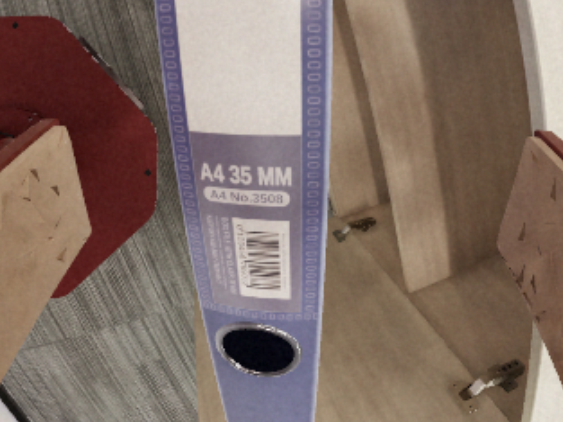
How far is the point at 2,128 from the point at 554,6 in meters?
0.91

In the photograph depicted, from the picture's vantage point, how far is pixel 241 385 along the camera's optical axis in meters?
0.15

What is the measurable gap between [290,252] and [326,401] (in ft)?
2.03

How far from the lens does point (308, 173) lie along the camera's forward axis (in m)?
0.10

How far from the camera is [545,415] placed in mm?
386

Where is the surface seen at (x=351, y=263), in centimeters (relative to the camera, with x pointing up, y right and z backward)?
(-11.5, 15.4, -95.1)

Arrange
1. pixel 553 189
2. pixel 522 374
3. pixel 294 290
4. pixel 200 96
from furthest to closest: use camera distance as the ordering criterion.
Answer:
pixel 522 374
pixel 294 290
pixel 200 96
pixel 553 189

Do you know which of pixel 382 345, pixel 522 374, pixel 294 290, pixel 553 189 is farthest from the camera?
pixel 382 345

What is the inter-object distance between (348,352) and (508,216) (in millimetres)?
703

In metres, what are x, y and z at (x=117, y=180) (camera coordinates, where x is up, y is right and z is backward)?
(0.060, -0.332, -0.844)

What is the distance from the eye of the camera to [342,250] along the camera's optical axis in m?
1.01

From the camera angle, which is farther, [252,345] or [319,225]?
[252,345]

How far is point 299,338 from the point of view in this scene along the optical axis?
0.432 feet

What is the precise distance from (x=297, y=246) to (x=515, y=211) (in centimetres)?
5.7

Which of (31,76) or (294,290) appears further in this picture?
(31,76)

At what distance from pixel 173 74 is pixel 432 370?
24.99 inches

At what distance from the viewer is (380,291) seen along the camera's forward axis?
823 mm

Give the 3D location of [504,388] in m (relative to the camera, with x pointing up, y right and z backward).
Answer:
(-0.251, 0.309, -0.522)

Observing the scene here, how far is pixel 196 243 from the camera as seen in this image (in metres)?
0.12

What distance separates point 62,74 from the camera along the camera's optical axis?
748mm

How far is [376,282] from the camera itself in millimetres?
852

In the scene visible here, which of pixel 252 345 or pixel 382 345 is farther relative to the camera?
pixel 382 345
